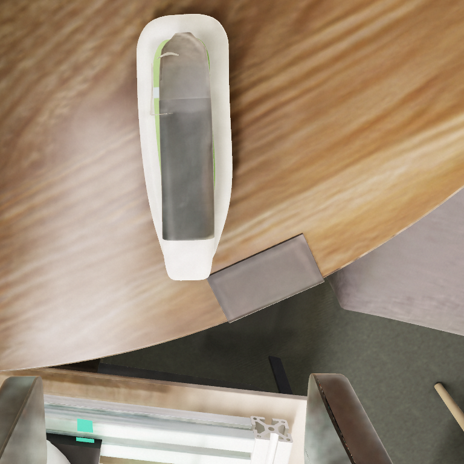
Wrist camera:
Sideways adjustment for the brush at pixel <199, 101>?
7 mm right
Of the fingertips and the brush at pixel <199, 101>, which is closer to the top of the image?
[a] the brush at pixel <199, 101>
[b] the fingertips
a
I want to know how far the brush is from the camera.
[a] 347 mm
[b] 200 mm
b
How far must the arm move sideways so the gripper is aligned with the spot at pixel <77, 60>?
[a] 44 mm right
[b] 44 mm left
b
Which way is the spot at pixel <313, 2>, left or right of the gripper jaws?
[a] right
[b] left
a
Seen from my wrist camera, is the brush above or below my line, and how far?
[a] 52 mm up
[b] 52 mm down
a
